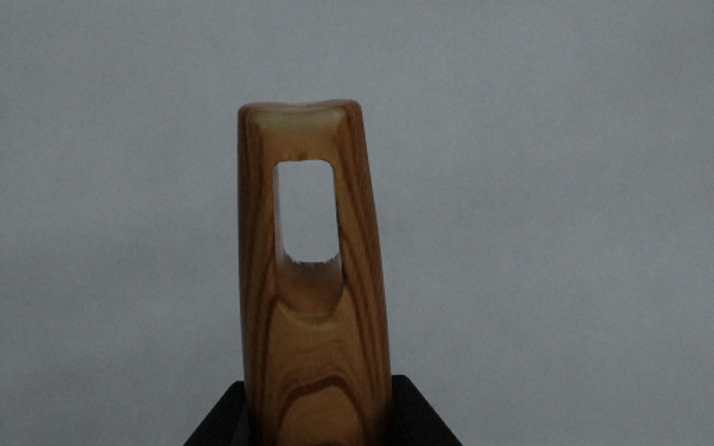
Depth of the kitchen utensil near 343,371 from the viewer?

8.6 centimeters

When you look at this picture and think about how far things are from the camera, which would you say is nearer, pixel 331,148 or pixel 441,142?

pixel 331,148

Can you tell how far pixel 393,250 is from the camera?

22.2 centimeters

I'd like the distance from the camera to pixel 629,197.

23.5 centimeters

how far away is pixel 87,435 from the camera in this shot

21.4 centimeters

